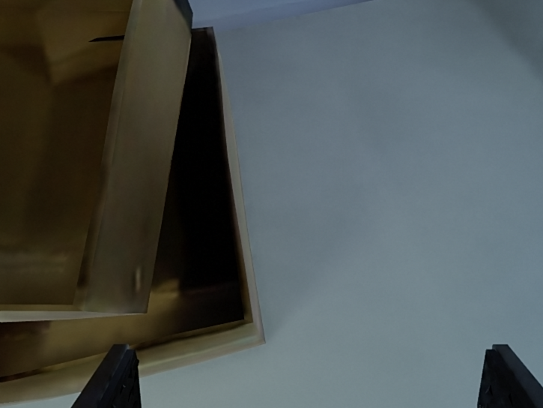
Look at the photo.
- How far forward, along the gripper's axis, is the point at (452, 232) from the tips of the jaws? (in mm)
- 321 millimetres
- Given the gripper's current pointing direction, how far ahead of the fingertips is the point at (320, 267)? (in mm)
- 300 millimetres
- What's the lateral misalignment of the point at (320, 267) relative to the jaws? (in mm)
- right by 20 millimetres
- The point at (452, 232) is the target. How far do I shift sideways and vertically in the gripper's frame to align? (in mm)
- right by 130 millimetres, then down by 62 millimetres
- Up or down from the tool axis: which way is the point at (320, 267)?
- down
